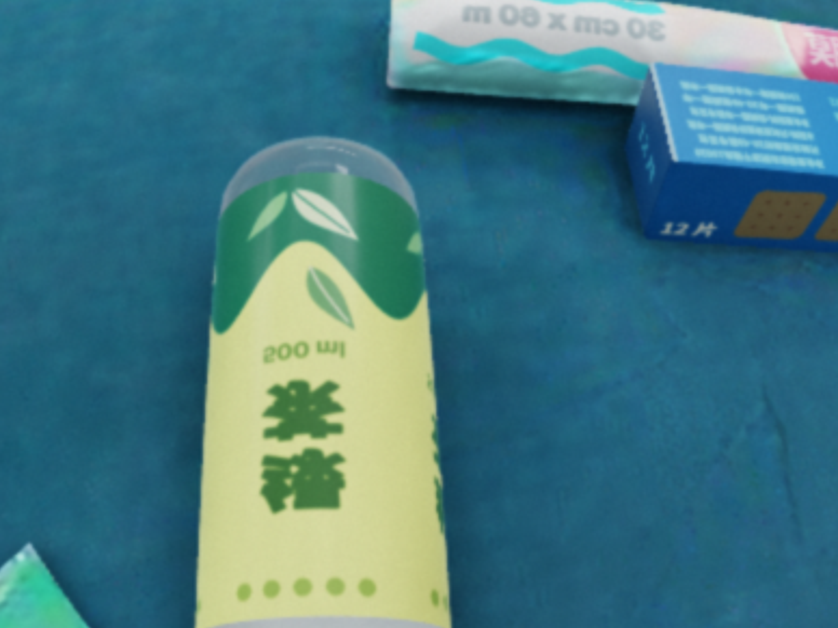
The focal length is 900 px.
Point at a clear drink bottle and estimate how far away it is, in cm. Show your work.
Pixel: (357, 380)
Edges: (201, 509), (442, 509)
Size in pixels = 442 - 201 = 241 px
Physical size ≈ 6.3 cm
Distance from the camera = focal length × physical size / size in pixels = 900 × 6.3 / 241 = 23.5 cm
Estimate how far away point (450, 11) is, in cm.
34.3
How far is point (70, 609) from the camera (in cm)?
25.6
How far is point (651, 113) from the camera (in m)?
0.32
